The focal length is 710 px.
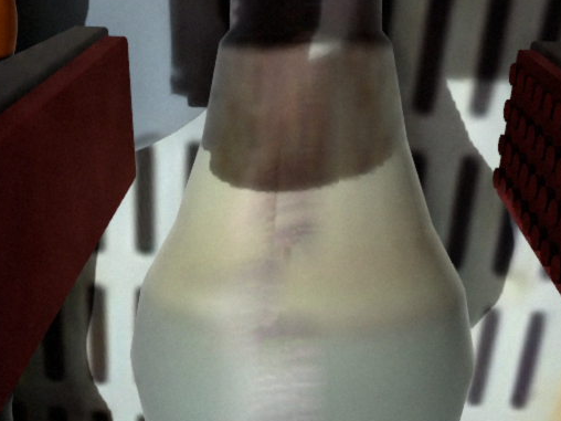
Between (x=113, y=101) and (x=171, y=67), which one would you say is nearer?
(x=113, y=101)

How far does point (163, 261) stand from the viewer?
11.4 centimetres

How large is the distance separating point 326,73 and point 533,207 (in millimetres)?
35

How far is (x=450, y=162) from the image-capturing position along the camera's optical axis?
14.3 centimetres

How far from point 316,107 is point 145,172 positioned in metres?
0.054

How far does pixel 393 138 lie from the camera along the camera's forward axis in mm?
110

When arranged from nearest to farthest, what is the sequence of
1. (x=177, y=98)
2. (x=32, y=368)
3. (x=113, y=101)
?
(x=113, y=101), (x=177, y=98), (x=32, y=368)

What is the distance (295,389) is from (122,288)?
70mm

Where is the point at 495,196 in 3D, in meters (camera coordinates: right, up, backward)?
(0.044, 0.003, -0.146)

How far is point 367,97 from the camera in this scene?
10.6cm

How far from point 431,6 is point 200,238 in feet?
0.204

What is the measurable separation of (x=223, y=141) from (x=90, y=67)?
30 millimetres

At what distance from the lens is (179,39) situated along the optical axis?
13.0 cm

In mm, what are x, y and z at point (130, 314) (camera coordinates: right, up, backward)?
(-33, -23, -159)

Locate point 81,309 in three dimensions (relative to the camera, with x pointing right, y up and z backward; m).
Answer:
(-0.044, -0.022, -0.159)

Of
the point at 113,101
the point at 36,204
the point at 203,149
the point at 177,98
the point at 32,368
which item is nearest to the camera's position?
the point at 36,204

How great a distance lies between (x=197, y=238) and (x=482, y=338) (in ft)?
0.264

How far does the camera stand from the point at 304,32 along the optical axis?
0.104 m

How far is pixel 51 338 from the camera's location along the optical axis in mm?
162

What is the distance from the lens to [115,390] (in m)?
0.167

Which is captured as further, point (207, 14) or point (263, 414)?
point (207, 14)

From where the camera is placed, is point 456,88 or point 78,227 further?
point 456,88

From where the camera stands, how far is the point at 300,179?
102 mm
